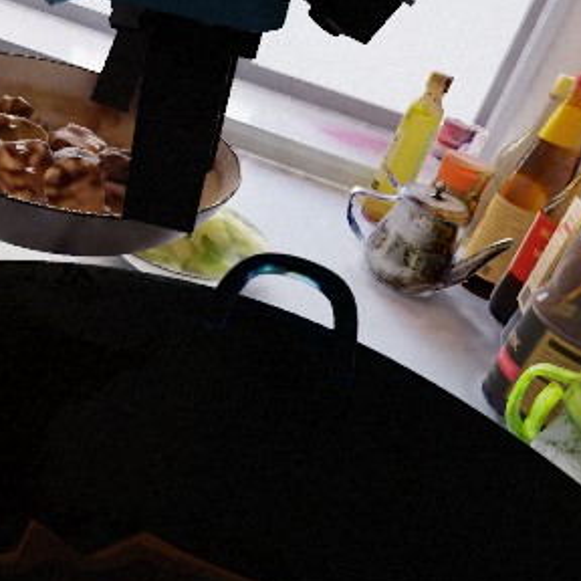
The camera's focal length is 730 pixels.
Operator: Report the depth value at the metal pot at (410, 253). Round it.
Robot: 83 centimetres
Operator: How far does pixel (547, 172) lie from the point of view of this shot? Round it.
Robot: 86 centimetres
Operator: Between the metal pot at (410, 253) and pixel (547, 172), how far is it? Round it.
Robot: 18 centimetres
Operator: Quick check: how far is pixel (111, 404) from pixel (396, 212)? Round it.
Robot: 56 centimetres
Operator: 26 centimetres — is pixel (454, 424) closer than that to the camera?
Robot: No
